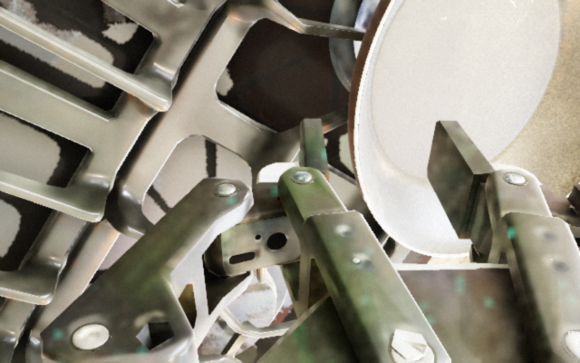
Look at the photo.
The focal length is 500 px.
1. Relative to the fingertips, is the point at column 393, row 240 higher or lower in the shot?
In the shot, the point at column 393, row 240 appears lower than the fingertips.
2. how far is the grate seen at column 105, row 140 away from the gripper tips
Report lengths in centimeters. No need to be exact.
14 cm.
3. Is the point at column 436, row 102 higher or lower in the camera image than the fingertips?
The point at column 436, row 102 is higher in the camera image.
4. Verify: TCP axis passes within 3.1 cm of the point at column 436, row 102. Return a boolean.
false
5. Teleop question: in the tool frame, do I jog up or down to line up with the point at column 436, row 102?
In the tool frame, pointing straight at the point at column 436, row 102 requires the gripper to move down.
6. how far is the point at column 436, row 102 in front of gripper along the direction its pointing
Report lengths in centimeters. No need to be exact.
Close to 12 cm.
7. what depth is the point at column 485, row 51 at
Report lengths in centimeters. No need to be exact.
Approximately 29 cm.
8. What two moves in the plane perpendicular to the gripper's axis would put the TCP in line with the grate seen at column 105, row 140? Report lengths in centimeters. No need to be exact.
The sideways and vertical offset from the gripper's axis to the grate seen at column 105, row 140 is 12 cm left and 3 cm down.
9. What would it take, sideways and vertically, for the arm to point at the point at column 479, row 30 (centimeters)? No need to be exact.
Move 8 cm right and 1 cm up to align with the point at column 479, row 30.
